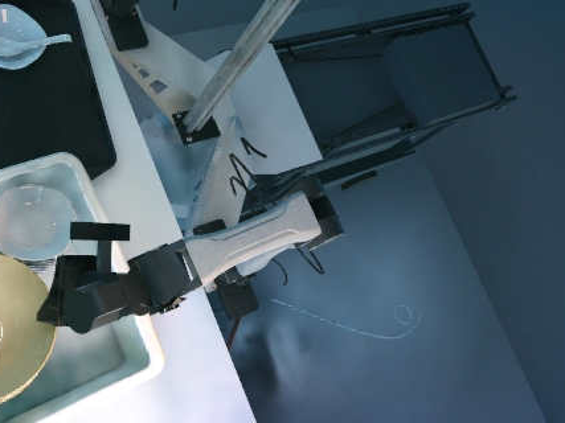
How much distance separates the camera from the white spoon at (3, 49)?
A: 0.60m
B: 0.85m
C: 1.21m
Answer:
C: 1.21m
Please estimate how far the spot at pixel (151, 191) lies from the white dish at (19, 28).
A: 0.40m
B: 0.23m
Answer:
A: 0.40m
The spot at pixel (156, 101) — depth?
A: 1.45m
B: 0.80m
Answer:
A: 1.45m
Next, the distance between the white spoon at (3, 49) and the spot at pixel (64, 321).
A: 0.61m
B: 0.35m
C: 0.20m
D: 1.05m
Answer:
A: 0.61m
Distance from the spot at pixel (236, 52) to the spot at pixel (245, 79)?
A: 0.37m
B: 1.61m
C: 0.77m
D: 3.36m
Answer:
A: 0.37m
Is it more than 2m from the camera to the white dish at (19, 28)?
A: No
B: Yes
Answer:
A: No
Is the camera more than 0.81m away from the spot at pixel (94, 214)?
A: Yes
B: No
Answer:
A: Yes
